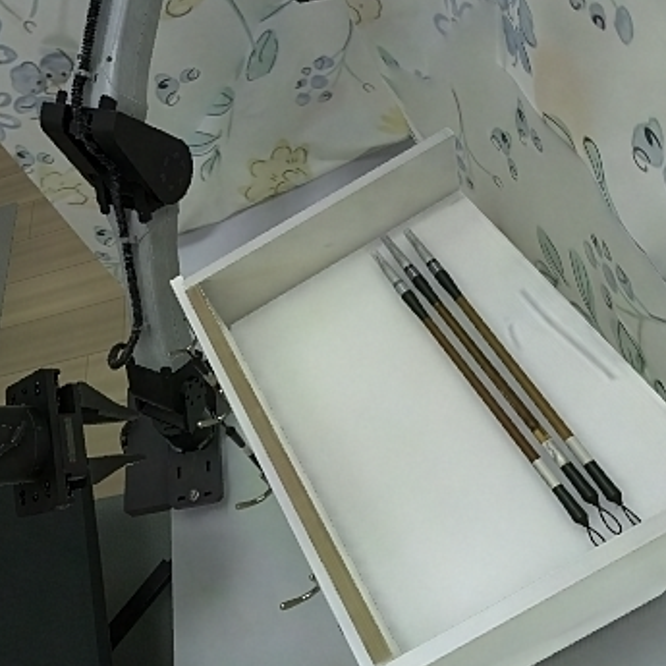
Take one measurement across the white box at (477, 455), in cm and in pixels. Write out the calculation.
Physical span ≈ 39.6 cm
Opposite edges: (314, 204), (591, 632)
Span in pixels = √((591 - 314)² + (632 - 204)²) = 510 px
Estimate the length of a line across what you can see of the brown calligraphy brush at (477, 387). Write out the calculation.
Physical span ≈ 26.3 cm
Opposite edges: (370, 250), (590, 530)
Span in pixels = √((590 - 370)² + (530 - 250)²) = 356 px
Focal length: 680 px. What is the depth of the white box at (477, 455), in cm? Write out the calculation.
Distance from the camera = focal length × physical span / span in pixels = 680 × 39.6 / 510 = 52.8 cm
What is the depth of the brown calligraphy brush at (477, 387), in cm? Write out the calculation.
Distance from the camera = focal length × physical span / span in pixels = 680 × 26.3 / 356 = 50.2 cm
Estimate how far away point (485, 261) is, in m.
0.545
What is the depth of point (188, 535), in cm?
85.0
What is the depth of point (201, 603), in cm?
80.2
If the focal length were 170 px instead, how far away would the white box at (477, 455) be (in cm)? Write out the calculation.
Distance from the camera = focal length × physical span / span in pixels = 170 × 39.6 / 510 = 13.2 cm
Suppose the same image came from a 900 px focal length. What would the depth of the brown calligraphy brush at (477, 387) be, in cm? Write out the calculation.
Distance from the camera = focal length × physical span / span in pixels = 900 × 26.3 / 356 = 66.5 cm
